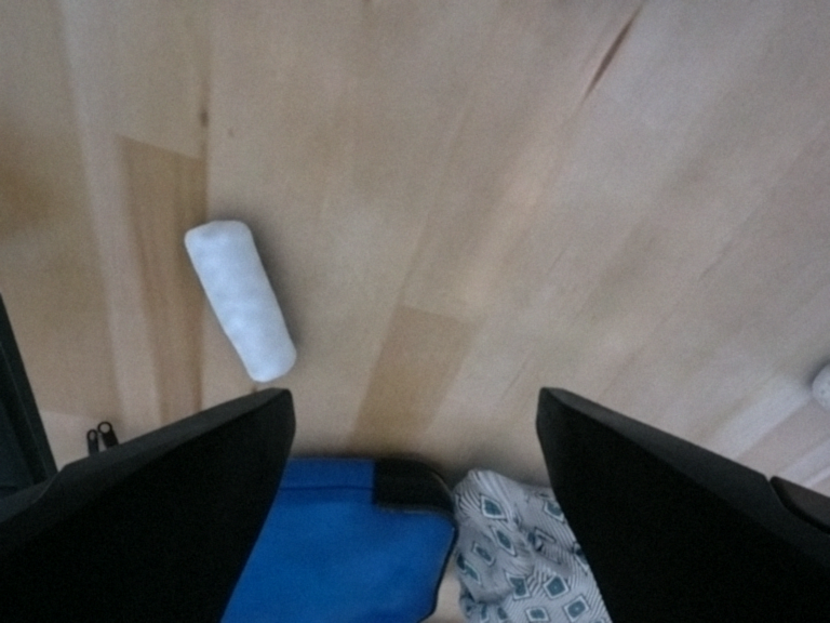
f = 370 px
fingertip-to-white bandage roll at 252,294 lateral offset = Left 6.9 cm
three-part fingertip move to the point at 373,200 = Left 1.8 cm / up 2.5 cm / forward 10.5 cm
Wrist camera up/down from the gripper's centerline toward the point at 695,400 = Down
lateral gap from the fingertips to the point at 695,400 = Right 18.0 cm
